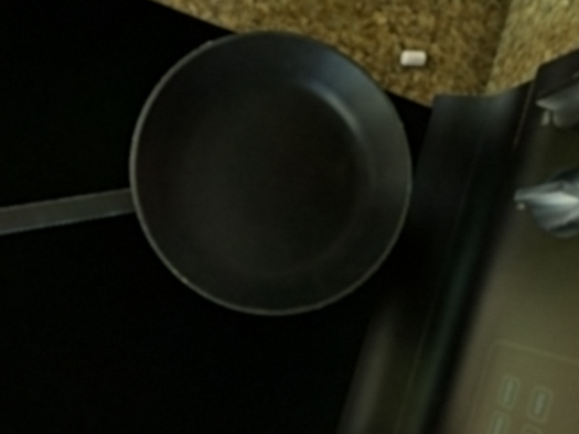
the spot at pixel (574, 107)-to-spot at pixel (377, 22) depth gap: 24.1 centimeters.
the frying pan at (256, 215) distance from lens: 54.7 centimeters.
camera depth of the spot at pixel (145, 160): 49.0 centimeters.
